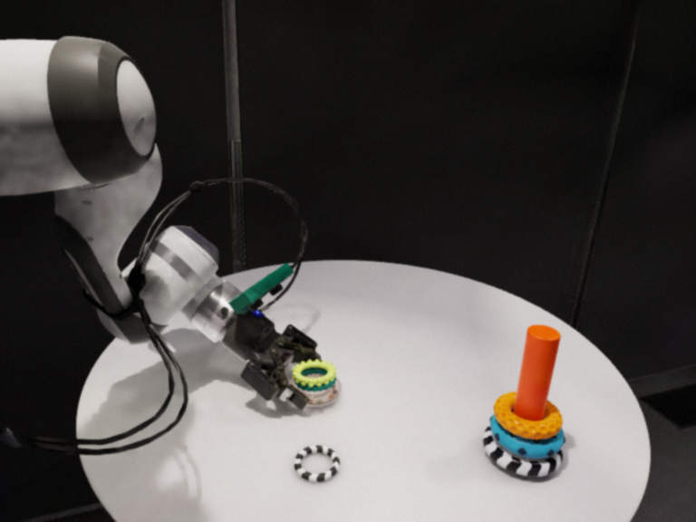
Q: What's the depth of the ring stacking rack at (537, 371) in this frame?
A: 67.0cm.
Q: What's the depth of the orange yellow ring at (508, 420) in this frame?
A: 69.4cm.
Q: What's the depth of the clear ring at (317, 396) in this frame?
A: 78.6cm.
Q: What's the depth of the spot at pixel (109, 253) in this frame?
A: 58.8cm.
Q: What's the depth of the spot at pixel (428, 62) in this frame?
A: 173.9cm.
Q: What's the depth of the spot at pixel (326, 467) in this frame?
A: 70.2cm.
